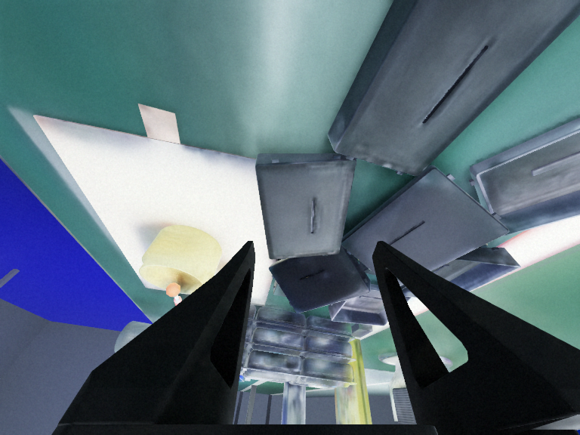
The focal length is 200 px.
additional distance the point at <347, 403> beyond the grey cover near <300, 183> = 204 mm
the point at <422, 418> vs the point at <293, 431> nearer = the point at <293, 431>
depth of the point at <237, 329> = 90 mm
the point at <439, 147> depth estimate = 99 mm
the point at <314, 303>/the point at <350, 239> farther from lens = the point at <314, 303>
